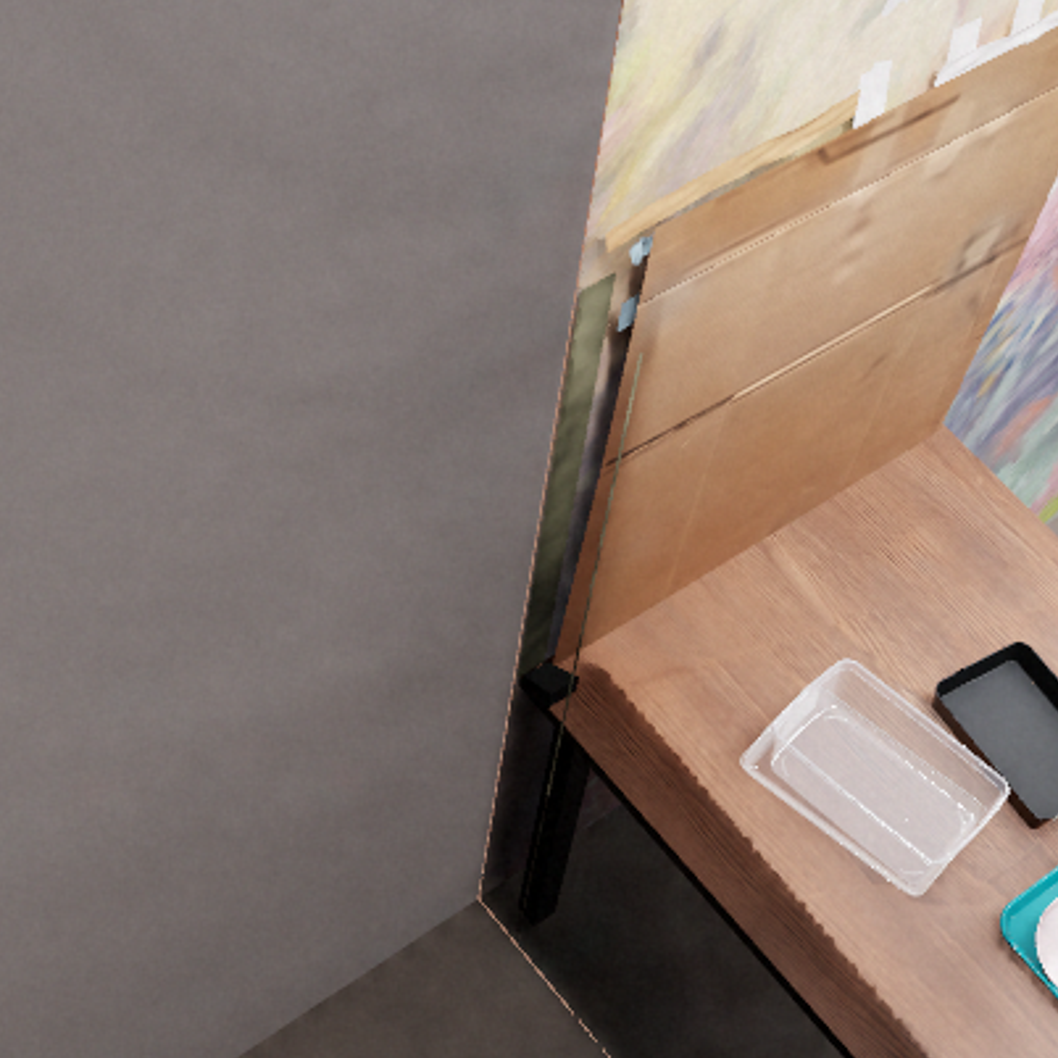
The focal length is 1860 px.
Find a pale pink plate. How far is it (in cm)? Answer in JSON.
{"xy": [1056, 922], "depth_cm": 264.9}
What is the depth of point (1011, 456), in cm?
348.4
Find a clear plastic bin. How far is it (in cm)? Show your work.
Position in the image: (906, 790)
Opposite edges: (837, 826), (926, 717)
Apparent span = √((926 − 837)² + (826 − 717)²) = 141 px
Real span ≈ 20.4 cm
Depth = focal length × real span / apparent span = 1860 × 20.4 / 141 = 269.1 cm
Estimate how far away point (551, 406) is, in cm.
221.1
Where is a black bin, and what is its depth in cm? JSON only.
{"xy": [1035, 714], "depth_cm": 282.4}
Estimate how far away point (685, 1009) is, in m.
3.35
